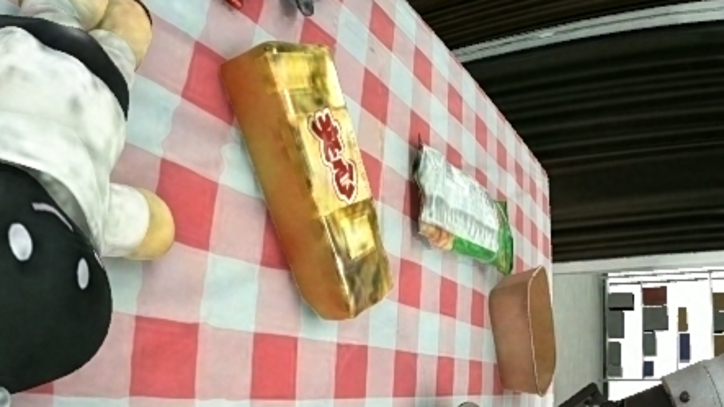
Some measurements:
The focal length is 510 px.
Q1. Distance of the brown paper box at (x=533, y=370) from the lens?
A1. about 60.6 centimeters

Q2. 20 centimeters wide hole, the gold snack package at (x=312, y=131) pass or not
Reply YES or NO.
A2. YES

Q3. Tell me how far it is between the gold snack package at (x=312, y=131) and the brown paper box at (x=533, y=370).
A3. about 43.6 centimeters

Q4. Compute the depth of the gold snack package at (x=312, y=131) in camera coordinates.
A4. about 27.6 centimeters

